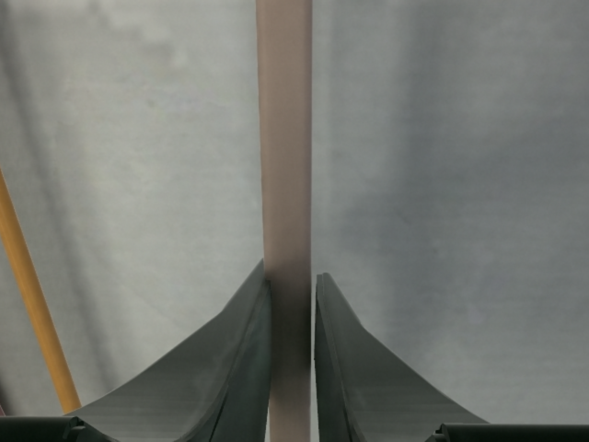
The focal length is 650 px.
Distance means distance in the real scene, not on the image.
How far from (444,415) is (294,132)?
0.190ft

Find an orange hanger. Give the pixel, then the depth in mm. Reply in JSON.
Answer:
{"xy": [0, 209], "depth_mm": 149}

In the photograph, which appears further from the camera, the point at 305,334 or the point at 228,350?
the point at 305,334

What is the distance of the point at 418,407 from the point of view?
7.4 cm

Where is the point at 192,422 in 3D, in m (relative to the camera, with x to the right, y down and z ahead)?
(-0.010, 0.020, 0.065)

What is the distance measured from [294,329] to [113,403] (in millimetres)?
63

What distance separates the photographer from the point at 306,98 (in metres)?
0.111

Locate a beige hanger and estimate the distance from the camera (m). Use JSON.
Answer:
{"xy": [280, 36], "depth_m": 0.106}

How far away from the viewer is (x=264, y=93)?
110mm

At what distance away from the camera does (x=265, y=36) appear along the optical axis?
0.106 m

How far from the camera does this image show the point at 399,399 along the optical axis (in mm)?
77

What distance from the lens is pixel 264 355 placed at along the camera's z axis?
0.399 ft

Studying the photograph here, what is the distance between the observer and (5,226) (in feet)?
0.496

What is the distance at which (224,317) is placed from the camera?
0.105 meters

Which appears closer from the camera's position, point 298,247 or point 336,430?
point 336,430

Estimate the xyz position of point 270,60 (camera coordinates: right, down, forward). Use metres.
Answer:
(-0.004, -0.026, 0.108)

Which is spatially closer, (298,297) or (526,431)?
(526,431)

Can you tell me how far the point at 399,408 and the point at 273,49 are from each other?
61 millimetres

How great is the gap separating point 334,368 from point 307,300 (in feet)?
0.134
